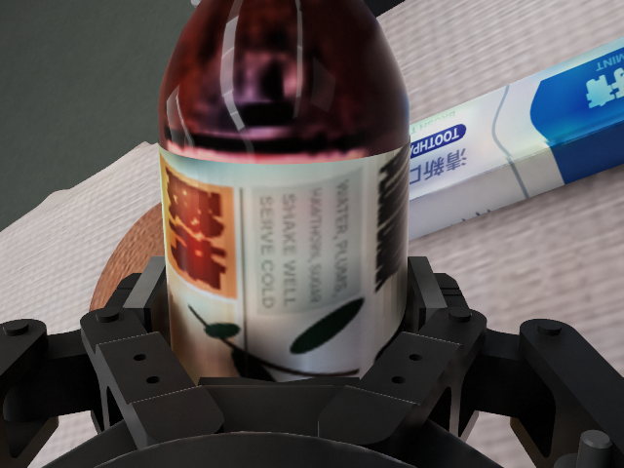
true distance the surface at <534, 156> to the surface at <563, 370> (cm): 22
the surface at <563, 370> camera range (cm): 14
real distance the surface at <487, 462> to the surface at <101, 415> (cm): 9
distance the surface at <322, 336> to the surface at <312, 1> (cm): 7
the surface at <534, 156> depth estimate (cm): 34
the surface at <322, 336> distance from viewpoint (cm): 17
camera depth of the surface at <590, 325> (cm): 33
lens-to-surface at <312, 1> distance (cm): 16
